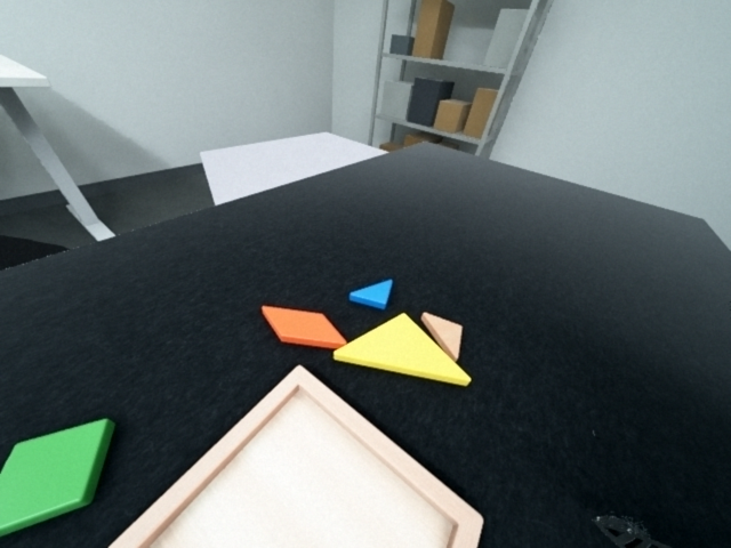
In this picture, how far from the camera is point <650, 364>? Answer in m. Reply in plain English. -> 0.210 metres from the camera.
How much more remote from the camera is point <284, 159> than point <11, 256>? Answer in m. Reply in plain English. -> I'd say 0.302 metres.
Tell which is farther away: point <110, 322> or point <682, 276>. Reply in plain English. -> Point <682, 276> is the farther one.
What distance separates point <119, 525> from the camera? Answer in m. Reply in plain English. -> I'd say 0.111 metres.
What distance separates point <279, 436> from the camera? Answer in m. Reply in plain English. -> 0.139 metres.
